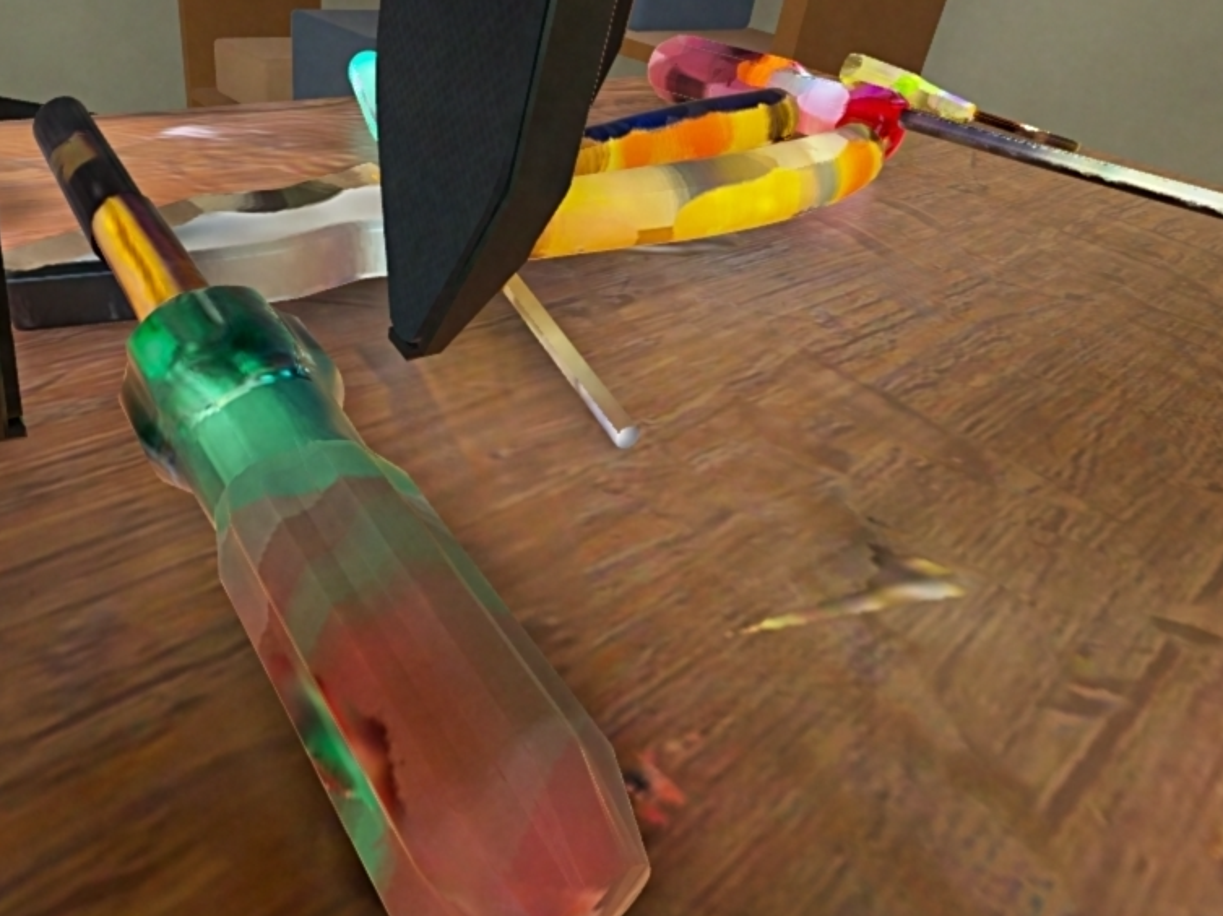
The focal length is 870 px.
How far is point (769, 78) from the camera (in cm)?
31.1
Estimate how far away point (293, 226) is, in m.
0.160
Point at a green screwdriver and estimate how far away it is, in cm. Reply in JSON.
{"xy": [624, 423], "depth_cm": 13.9}
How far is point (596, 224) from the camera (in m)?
0.180
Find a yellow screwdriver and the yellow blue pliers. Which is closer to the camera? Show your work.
Yellow screwdriver: pixel (864, 67), depth ≈ 43.3 cm
Yellow blue pliers: pixel (658, 181), depth ≈ 18.4 cm
Compare the depths: 18.4 < 43.3
Closer to the camera: yellow blue pliers
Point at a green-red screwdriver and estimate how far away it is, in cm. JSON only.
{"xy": [484, 762], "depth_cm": 6.7}
